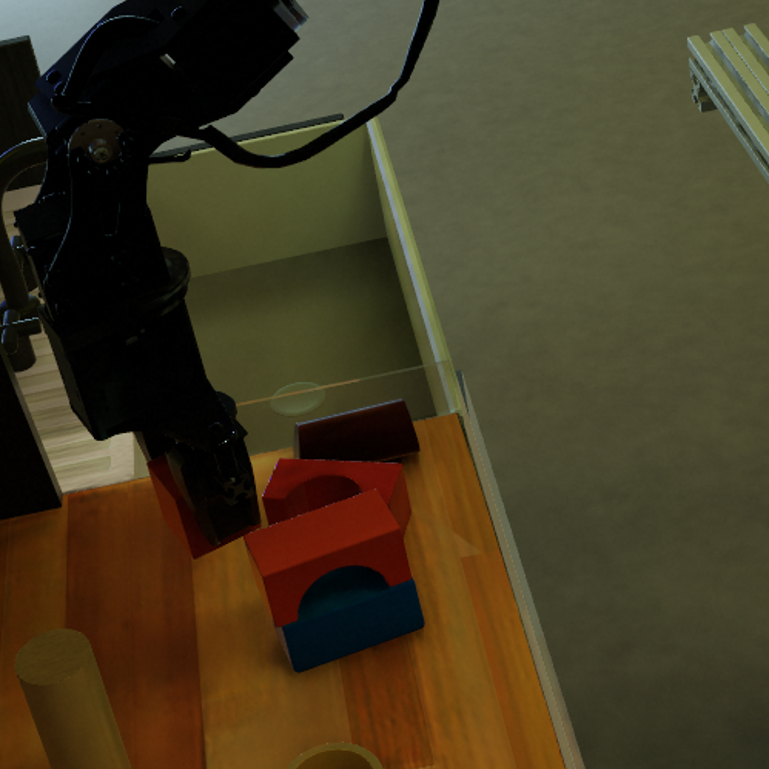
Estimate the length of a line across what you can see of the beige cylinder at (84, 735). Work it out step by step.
True span ≈ 2.8 cm
Edge pixels: (44, 749), (116, 725)
Span in the image = √((116 - 44)² + (749 - 725)²) = 76 px
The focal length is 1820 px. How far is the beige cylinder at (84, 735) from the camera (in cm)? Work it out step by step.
Distance from the camera = focal length · true span / span in the image = 1820 · 2.8 / 76 = 67.1 cm
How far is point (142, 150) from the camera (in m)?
0.60
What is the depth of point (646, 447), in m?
1.70
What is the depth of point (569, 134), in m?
2.23
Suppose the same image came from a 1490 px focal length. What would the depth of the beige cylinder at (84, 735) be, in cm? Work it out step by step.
Distance from the camera = focal length · true span / span in the image = 1490 · 2.8 / 76 = 54.9 cm
